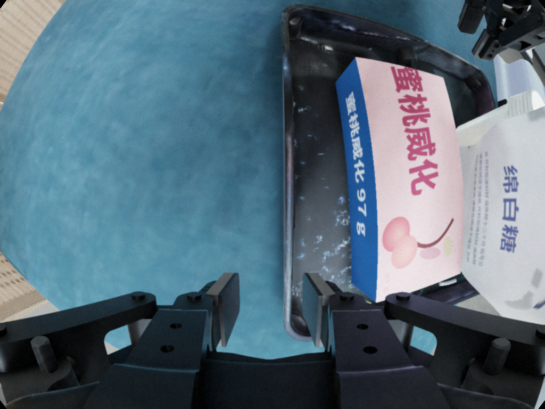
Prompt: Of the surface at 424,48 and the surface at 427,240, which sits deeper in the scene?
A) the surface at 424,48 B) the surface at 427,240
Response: A

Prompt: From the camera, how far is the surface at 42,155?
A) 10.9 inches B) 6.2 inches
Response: B

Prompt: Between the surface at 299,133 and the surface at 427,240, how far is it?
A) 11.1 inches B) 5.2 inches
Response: B

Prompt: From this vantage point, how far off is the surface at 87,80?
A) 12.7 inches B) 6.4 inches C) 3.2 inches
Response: B

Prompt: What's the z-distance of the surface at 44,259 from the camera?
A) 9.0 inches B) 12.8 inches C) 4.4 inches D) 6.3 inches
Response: D

